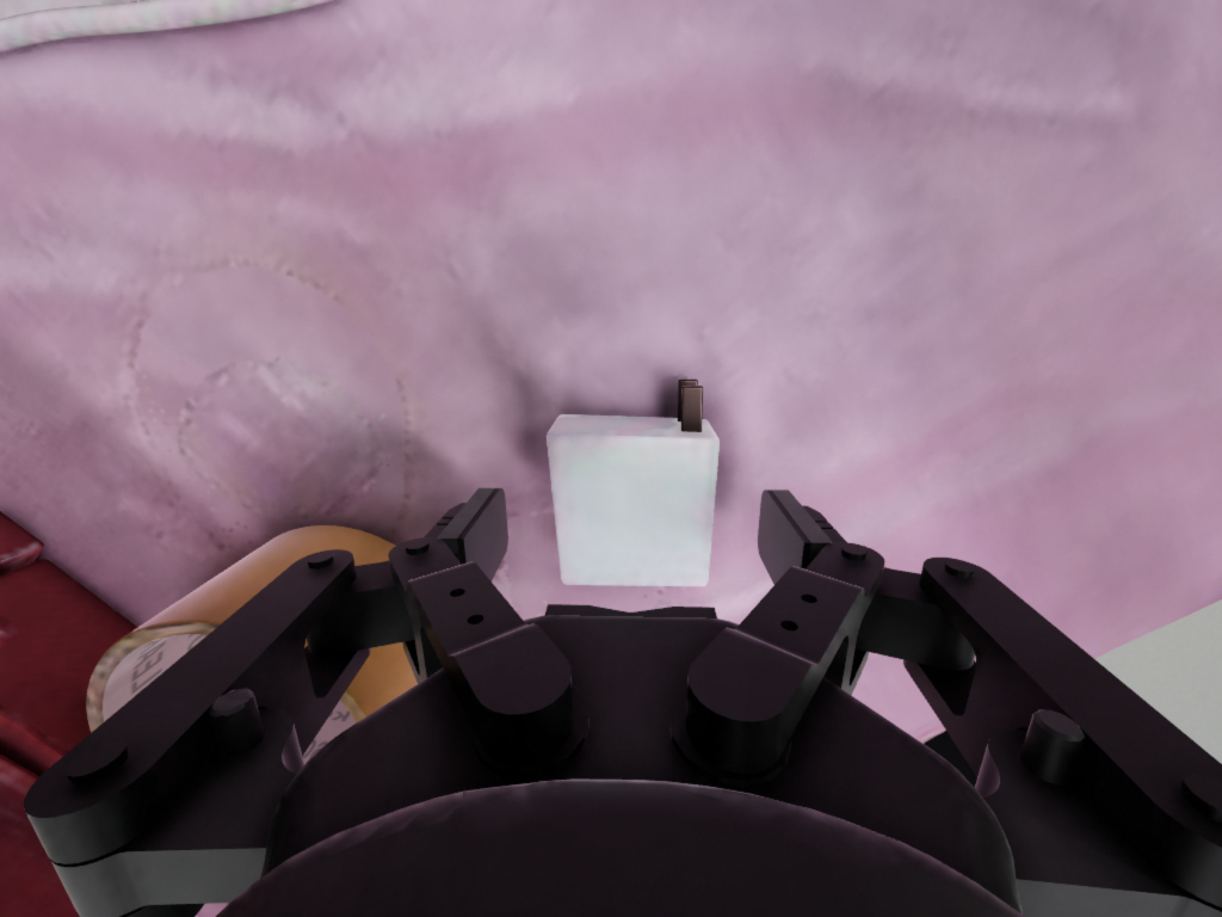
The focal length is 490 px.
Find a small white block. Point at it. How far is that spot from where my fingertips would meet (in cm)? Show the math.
Where the fingertips would meet: pixel (631, 513), depth: about 15.5 cm
Small white block: pixel (639, 468), depth: about 14.4 cm
Ahead = object depth - fingertip depth = 14.4 - 15.5 = -1.1 cm
Right of the fingertips: about 0.2 cm
Down from the fingertips: about -1.4 cm
Straight-line distance = sqrt(ahead^2 + right^2 + down^2) = sqrt((-1.1)^2 + 0.2^2 + (-1.4)^2) = 1.8 cm
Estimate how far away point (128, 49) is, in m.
0.140
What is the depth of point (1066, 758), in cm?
6.1
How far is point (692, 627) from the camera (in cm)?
8.3
